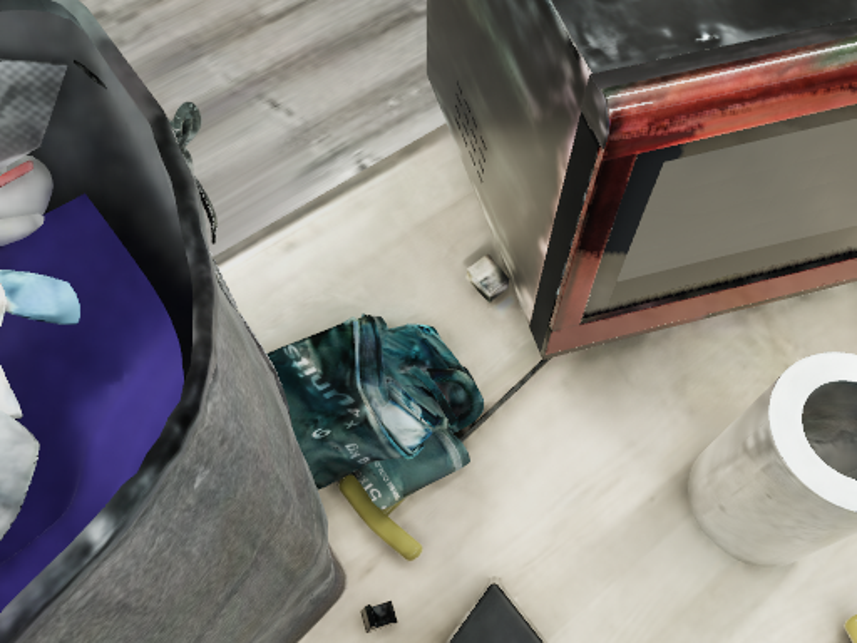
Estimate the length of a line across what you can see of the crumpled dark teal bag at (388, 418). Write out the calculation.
True span: about 14.0 cm
Opposite edges: (348, 320), (419, 490)
Span in the image = sqrt((419 - 348)^2 + (490 - 320)^2) = 184 px
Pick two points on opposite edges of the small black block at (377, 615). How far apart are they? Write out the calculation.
True span: about 2.3 cm
Opposite edges: (363, 620), (394, 611)
Span in the image = sqrt((394 - 363)^2 + (620 - 611)^2) = 32 px
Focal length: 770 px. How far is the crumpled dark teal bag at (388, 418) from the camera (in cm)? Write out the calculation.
Distance from the camera = focal length * true span / span in the image = 770 * 14.0 / 184 = 58.6 cm
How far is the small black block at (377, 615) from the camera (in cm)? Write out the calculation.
Distance from the camera = focal length * true span / span in the image = 770 * 2.3 / 32 = 55.3 cm
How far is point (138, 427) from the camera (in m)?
0.371
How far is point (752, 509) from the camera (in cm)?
49.7
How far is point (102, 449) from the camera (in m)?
0.371
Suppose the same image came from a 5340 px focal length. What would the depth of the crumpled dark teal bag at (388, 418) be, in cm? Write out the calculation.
Distance from the camera = focal length * true span / span in the image = 5340 * 14.0 / 184 = 406.3 cm
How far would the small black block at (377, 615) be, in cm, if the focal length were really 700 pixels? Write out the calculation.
Distance from the camera = focal length * true span / span in the image = 700 * 2.3 / 32 = 50.3 cm
